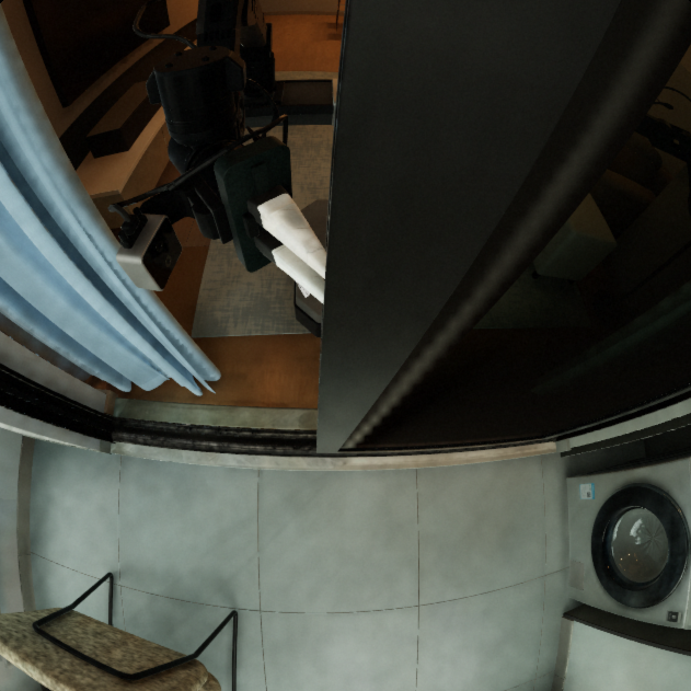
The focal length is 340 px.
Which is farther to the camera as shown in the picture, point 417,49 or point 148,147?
point 148,147

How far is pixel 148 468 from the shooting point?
1129 mm

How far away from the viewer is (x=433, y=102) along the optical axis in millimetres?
80

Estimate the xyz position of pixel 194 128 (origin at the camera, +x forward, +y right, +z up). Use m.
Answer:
(0.195, -0.112, 0.160)

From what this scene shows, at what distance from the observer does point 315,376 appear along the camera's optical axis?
1.34 m

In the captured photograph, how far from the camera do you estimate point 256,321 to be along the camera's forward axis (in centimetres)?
139.9

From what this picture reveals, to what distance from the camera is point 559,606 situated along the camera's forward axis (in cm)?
99.3

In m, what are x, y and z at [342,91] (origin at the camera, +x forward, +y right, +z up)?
(0.078, -0.001, 0.074)

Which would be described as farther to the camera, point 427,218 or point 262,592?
point 262,592

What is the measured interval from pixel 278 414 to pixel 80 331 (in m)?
0.76

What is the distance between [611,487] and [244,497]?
1404 mm

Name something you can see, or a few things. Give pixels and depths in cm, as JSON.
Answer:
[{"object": "washing machine", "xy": [653, 569], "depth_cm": 59.5}]

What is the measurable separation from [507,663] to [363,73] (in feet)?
6.02

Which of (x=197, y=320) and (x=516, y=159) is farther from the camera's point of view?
(x=197, y=320)

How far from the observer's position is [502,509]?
1181 mm

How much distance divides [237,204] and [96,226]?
0.46 metres

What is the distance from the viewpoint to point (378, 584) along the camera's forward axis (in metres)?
1.04

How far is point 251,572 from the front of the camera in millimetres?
1021
